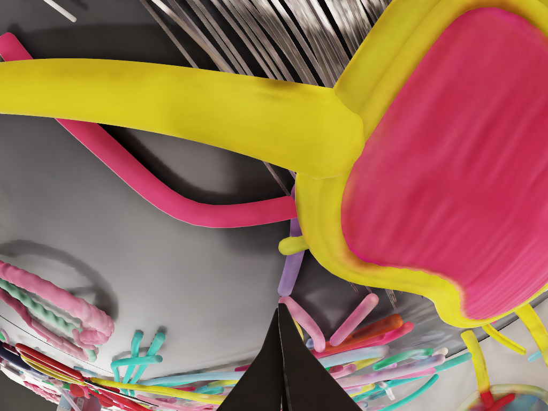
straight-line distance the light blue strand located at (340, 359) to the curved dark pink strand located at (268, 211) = 10.4 centimeters.
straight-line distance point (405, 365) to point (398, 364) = 9.3 centimeters.
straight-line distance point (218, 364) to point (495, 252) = 19.9 centimeters.
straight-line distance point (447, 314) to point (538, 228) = 5.9 centimeters.
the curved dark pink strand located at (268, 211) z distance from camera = 8.3 centimeters.
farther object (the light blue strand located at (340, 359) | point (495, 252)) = The light blue strand located at (340, 359).
